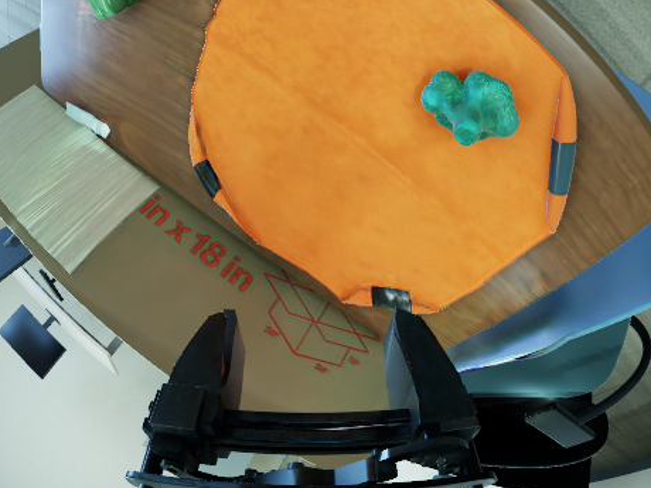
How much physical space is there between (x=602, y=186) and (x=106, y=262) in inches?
17.43

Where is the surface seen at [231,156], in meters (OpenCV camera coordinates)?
(-0.086, -0.081, 0.298)

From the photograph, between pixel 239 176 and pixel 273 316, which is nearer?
pixel 239 176

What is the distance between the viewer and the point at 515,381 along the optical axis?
0.682 metres

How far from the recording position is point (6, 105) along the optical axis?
310 millimetres

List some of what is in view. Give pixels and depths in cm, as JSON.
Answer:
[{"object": "small pale strip", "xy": [92, 122], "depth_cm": 34.1}, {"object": "teal-green vegetable", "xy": [486, 99], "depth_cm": 16.2}]

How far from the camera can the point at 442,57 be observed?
180 mm

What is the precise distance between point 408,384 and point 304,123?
8.26 inches

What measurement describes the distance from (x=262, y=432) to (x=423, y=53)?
0.696ft

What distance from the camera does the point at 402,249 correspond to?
292mm

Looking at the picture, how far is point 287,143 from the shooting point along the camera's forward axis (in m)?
0.267

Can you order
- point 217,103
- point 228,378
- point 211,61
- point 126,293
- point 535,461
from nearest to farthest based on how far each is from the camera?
point 228,378 → point 211,61 → point 217,103 → point 126,293 → point 535,461

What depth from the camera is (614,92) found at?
0.471ft

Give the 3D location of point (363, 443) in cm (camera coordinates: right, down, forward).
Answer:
(1.1, 5.5, 8.2)

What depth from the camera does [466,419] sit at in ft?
0.258

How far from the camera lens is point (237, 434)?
8.1cm

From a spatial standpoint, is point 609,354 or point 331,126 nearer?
point 331,126

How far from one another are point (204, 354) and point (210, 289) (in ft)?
0.846
